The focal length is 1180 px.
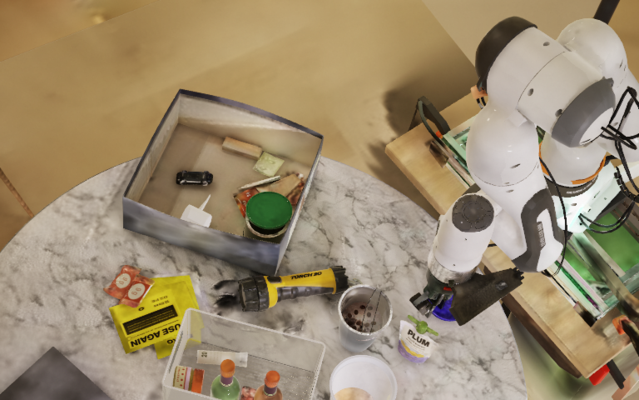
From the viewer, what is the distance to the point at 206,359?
2.120 m

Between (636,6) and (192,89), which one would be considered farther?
(192,89)

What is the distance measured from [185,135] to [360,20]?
127.6 centimetres

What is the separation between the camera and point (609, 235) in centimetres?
230.5

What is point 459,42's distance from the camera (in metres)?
3.535

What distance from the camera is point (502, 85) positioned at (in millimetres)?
1683

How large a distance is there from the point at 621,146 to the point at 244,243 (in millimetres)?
706

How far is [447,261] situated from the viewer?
6.618 feet

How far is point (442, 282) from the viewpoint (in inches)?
81.87

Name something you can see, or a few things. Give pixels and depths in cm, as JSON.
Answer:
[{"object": "green round lid", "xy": [270, 212], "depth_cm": 224.0}, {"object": "shoe box", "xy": [196, 123], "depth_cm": 239.3}, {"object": "small red packet", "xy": [123, 284], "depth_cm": 220.2}, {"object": "yellow flat packet", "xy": [155, 312], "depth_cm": 218.3}]

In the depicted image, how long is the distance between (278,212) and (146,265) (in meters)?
0.270

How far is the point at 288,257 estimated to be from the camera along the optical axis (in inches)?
89.69

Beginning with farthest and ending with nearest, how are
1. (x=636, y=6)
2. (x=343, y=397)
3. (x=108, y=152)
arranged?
(x=108, y=152), (x=636, y=6), (x=343, y=397)

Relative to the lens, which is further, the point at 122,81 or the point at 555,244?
the point at 122,81

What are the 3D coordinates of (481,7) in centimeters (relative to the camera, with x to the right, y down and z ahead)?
(49.6, -58.8, 361.3)

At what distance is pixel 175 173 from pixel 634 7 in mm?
1081

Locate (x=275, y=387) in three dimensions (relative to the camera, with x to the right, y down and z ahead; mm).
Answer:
(-73, 312, 1970)

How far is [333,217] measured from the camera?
7.668 feet
